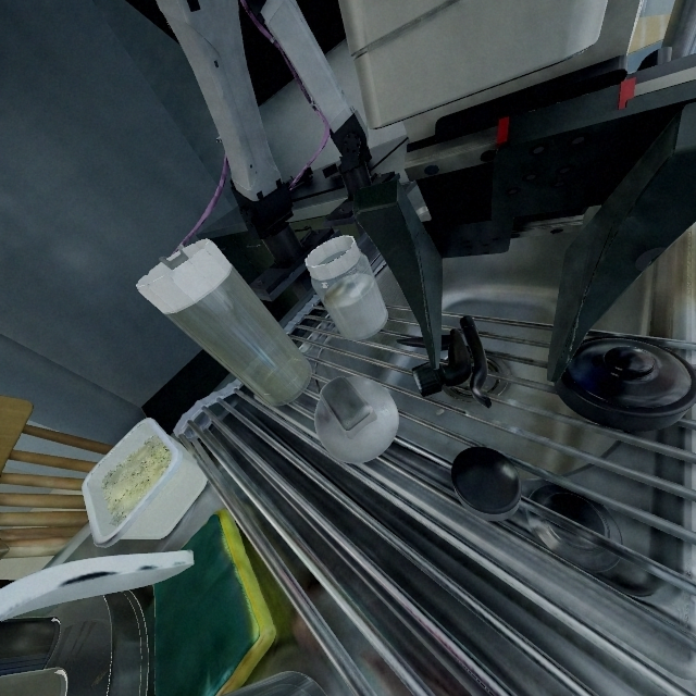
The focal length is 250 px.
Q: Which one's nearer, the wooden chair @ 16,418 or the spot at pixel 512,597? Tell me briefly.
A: It looks like the spot at pixel 512,597 is nearer.
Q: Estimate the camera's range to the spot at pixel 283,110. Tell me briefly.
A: I'd say 1.298 m.
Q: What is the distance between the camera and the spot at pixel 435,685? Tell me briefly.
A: Roughly 0.123 m.
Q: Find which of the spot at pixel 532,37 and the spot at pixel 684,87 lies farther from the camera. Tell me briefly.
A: The spot at pixel 684,87 is the farther one.
